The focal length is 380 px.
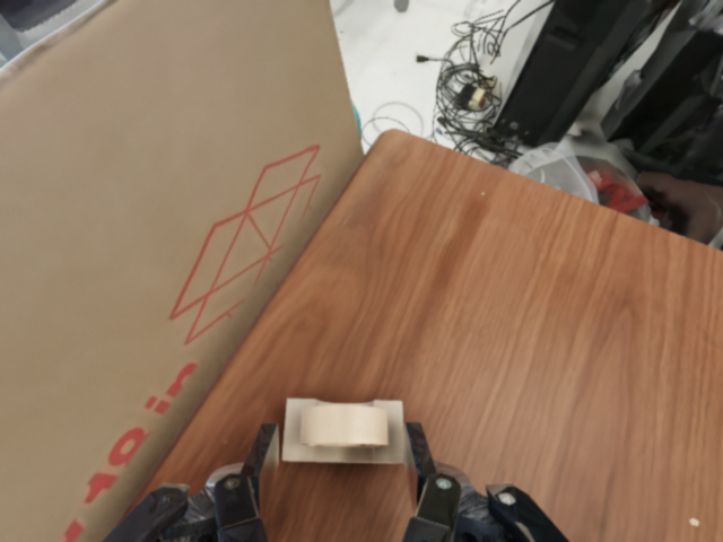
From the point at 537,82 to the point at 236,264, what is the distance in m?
1.18

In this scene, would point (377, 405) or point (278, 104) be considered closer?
point (377, 405)

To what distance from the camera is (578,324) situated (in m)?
0.25

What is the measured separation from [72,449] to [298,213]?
187 millimetres

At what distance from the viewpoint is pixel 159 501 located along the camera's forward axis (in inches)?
4.61

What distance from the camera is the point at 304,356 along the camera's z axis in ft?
0.78

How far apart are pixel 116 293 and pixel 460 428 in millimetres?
195

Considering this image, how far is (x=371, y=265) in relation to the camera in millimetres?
268

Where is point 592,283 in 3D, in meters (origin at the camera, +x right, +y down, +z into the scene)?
(0.159, 0.009, 0.268)

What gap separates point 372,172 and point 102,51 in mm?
197

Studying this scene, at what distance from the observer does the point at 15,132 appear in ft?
0.41

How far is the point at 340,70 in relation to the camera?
0.882 feet

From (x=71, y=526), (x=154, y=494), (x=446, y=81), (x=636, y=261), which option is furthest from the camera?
(x=446, y=81)

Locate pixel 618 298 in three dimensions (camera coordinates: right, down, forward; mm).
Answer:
(173, 19, 264)

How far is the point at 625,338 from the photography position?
25.1 cm

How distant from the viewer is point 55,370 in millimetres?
159

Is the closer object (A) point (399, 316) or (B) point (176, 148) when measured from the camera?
(B) point (176, 148)
